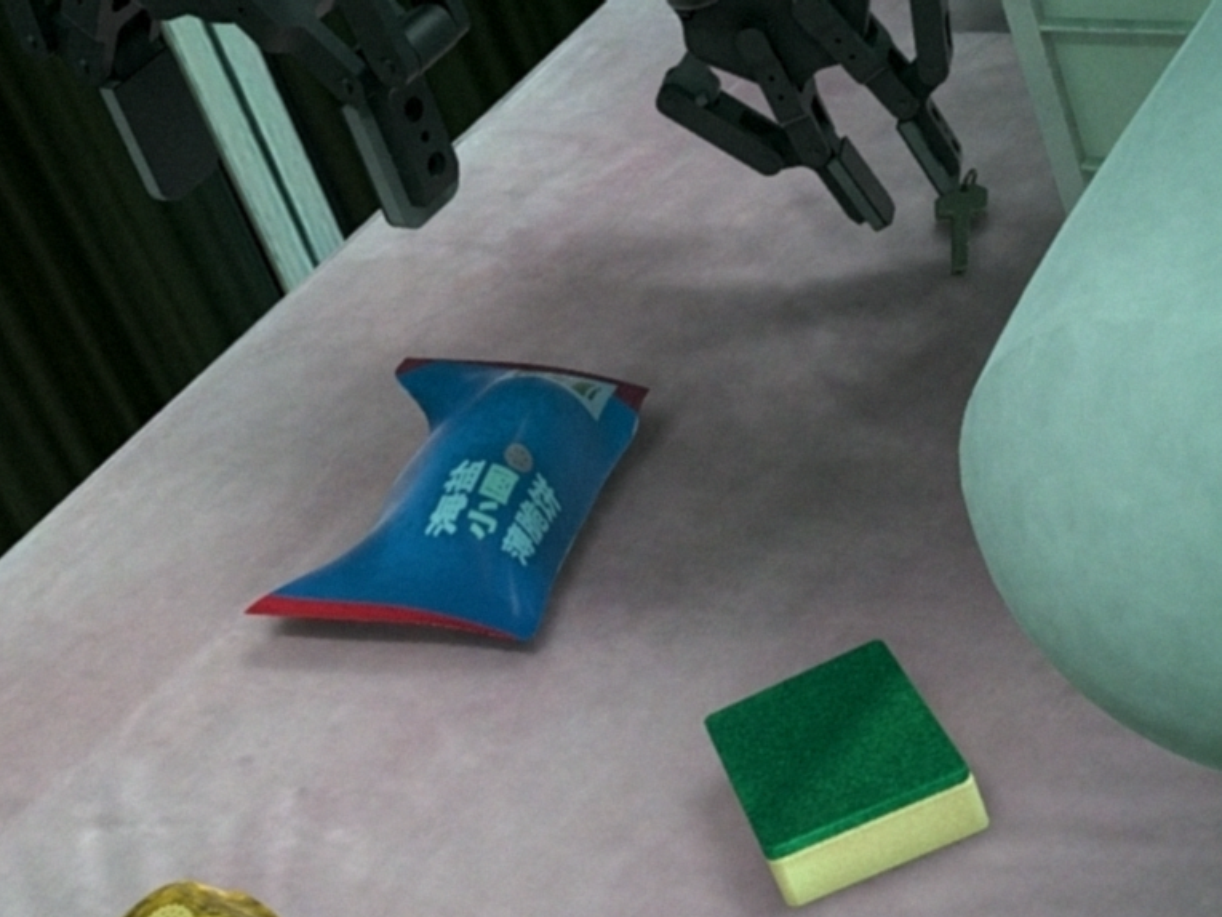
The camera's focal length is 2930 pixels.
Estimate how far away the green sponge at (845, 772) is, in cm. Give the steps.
True size ≈ 6.9 cm
Opposite edges: (746, 817), (943, 728)
Size in the image = √((943 - 746)² + (817 - 728)²) = 216 px
Distance from the camera = focal length × true size / size in the image = 2930 × 6.9 / 216 = 93.6 cm
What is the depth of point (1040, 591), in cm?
45.7
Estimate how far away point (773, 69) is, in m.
1.171
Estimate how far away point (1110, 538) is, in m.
0.437
